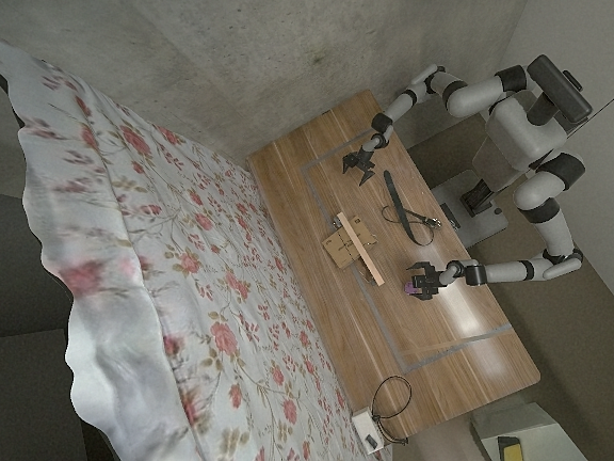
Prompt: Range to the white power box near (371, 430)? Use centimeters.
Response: 102.9

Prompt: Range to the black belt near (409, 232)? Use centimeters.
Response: 112.4

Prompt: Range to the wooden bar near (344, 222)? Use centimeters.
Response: 117.2

